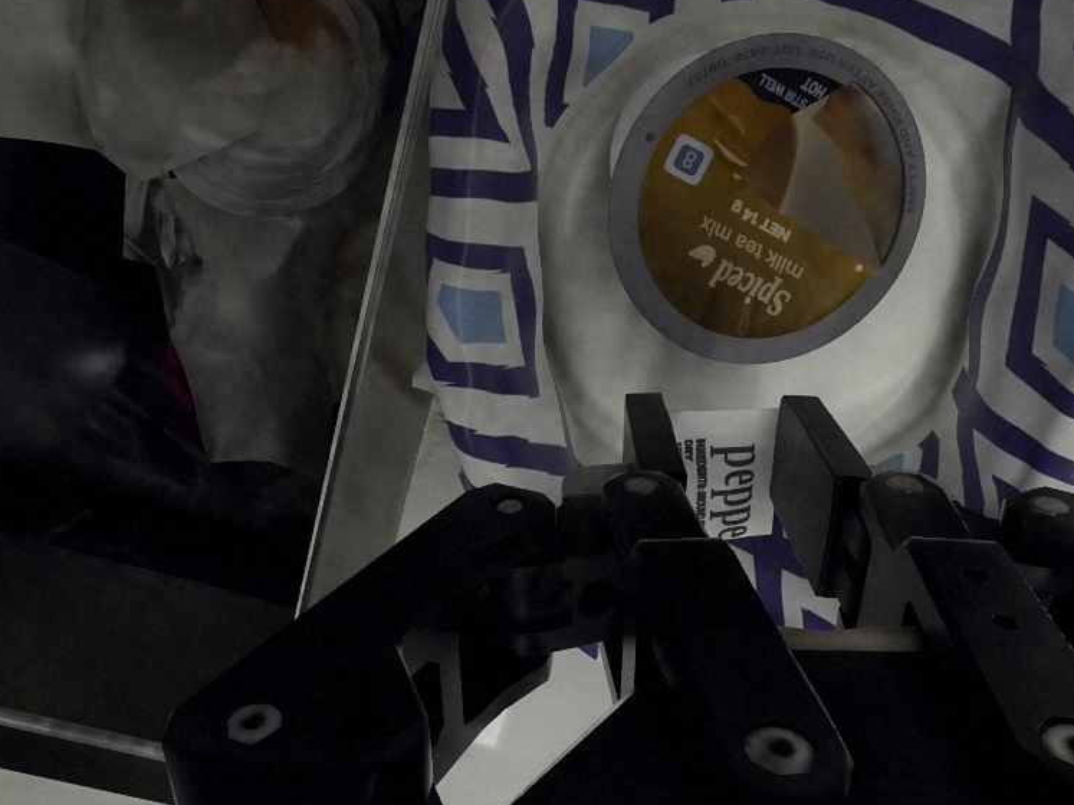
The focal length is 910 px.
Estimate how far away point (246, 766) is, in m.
0.078
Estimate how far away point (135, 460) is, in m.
0.415
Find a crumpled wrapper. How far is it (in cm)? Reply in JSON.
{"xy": [160, 250], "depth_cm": 38.8}
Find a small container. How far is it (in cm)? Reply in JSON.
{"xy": [785, 166], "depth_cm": 18.0}
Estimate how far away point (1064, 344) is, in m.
0.153
